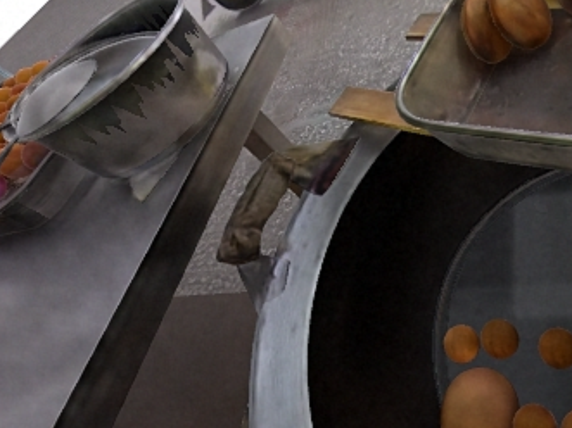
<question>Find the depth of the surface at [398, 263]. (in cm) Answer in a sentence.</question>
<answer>I'd estimate 52.8 cm.</answer>
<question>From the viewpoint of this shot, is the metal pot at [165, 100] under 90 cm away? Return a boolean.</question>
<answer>true</answer>
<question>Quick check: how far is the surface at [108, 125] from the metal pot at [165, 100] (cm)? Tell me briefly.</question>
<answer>Roughly 4.9 cm.</answer>
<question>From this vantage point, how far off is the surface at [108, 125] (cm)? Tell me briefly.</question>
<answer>Close to 44.2 cm.</answer>
